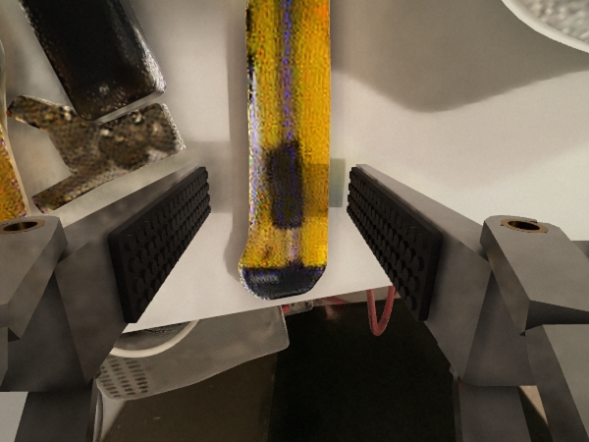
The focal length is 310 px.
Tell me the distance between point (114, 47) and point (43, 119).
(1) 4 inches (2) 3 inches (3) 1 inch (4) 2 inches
(4) 2 inches
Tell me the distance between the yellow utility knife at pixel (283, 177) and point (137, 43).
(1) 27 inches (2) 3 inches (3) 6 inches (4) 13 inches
(2) 3 inches
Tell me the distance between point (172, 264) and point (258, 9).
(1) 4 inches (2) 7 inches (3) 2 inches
(1) 4 inches
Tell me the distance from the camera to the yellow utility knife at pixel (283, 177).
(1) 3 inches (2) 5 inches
(2) 5 inches
